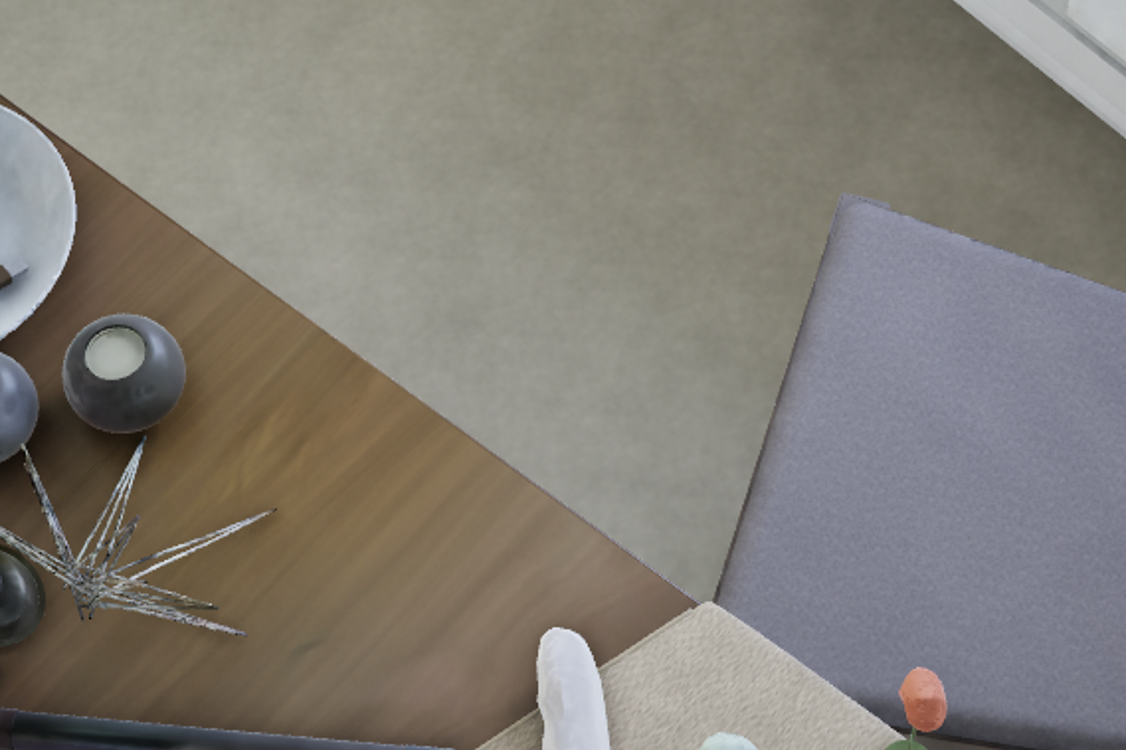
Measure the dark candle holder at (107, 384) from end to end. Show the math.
Physical span ≈ 7.5 cm
Edges: (63, 374), (186, 374)
Span in pixels = 186 - 63 = 123 px
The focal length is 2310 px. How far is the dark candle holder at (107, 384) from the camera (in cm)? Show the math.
Distance from the camera = focal length · physical span / span in pixels = 2310 · 7.5 / 123 = 140.9 cm
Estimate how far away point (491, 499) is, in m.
1.468
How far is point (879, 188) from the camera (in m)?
2.478
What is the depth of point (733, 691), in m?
1.400
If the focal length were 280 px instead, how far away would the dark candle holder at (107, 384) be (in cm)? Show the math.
Distance from the camera = focal length · physical span / span in pixels = 280 · 7.5 / 123 = 17.1 cm
